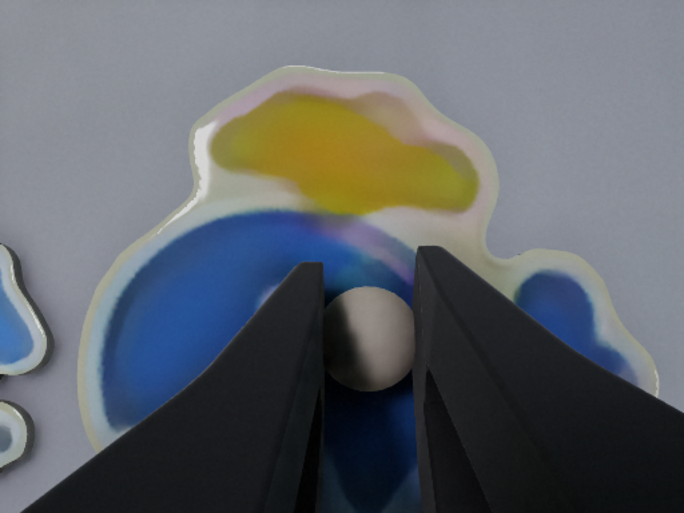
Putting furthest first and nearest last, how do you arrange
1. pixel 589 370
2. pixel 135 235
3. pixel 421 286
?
pixel 135 235
pixel 421 286
pixel 589 370

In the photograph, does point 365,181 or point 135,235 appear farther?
point 135,235

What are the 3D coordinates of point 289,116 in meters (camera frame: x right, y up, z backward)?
(-0.007, 0.019, -0.094)

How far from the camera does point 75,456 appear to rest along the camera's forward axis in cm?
15.7

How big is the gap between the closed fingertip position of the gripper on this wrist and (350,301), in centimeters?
0.4

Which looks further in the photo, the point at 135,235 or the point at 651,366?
the point at 135,235

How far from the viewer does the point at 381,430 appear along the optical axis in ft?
0.30

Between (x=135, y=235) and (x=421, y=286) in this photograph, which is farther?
(x=135, y=235)

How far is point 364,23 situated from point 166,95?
53 mm

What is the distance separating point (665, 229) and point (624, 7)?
5.7 cm

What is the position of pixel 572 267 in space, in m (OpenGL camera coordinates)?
(0.031, -0.002, -0.092)

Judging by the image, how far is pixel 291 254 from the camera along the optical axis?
9.2 centimetres

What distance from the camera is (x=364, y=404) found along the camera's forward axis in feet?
0.30

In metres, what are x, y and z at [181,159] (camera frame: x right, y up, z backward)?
(-0.039, 0.024, -0.169)

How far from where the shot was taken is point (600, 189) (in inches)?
6.46

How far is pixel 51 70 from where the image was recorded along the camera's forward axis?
0.572 feet

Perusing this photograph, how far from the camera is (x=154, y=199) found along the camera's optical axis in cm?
16.7

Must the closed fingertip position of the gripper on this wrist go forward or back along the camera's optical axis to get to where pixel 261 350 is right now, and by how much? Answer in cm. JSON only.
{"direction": "back", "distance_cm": 3.1}

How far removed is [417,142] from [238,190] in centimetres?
2.5

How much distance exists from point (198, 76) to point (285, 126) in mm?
88

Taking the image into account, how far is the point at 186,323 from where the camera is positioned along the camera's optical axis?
0.09 metres

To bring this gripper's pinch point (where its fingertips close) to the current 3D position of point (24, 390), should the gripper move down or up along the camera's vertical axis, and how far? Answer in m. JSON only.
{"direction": "down", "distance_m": 0.026}

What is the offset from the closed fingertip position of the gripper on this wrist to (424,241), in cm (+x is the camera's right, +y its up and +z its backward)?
(0.8, 0.7, -0.7)

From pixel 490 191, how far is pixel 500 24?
0.313ft

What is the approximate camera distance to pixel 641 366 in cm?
9.1

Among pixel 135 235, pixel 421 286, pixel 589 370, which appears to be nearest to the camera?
pixel 589 370
